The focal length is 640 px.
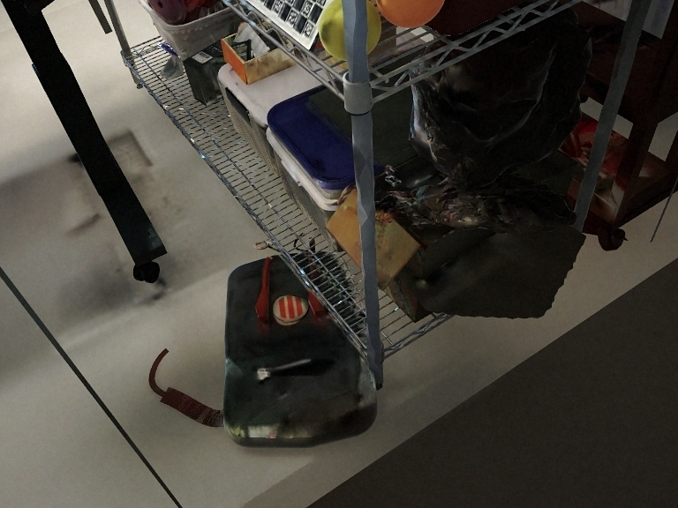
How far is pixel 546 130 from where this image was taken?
1.12m

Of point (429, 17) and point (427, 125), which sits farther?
point (427, 125)

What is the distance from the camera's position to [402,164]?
1194 mm

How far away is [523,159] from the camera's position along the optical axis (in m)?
1.11

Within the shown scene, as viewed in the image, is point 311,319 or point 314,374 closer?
point 314,374

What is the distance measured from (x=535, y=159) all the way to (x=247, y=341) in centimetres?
64.3

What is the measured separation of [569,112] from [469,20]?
1.402 feet

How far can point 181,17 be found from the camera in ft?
5.79

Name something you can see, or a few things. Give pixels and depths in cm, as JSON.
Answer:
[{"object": "dark backpack", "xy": [321, 390], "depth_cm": 119.5}]

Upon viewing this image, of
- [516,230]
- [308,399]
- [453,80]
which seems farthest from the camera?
[308,399]

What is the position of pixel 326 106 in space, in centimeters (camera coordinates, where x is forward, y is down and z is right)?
(134.4, -31.1, -2.7)

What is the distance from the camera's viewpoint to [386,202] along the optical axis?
1100mm

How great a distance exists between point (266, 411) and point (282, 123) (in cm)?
59.1

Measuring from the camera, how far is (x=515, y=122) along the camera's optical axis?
3.387ft

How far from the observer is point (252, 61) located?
1.47 meters

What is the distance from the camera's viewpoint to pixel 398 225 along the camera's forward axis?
107.5 centimetres

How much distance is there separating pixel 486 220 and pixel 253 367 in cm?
52.3

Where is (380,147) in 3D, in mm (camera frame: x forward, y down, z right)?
(1240, -205, 79)
